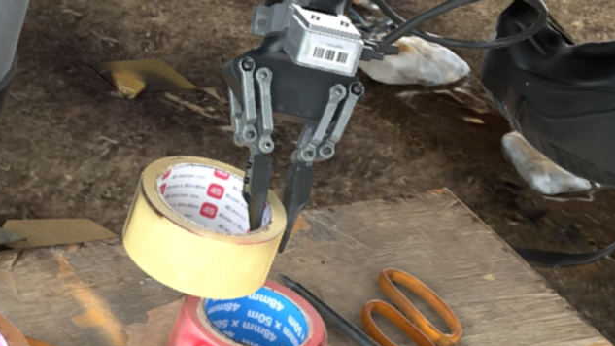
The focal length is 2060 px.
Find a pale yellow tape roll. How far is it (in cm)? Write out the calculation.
Pixel: (189, 246)
Endpoints: (132, 204), (275, 252)
Size in the image = √((275 − 132)² + (252 − 204)²) = 151 px
Physical size ≈ 9.9 cm
Distance from the camera = focal length × physical size / size in the image = 2060 × 9.9 / 151 = 135.1 cm
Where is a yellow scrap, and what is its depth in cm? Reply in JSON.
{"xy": [130, 72], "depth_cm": 231.3}
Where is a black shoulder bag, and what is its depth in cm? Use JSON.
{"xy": [611, 123], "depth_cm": 181.3}
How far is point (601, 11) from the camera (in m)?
2.832
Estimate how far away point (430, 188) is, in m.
2.269
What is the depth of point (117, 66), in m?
2.315
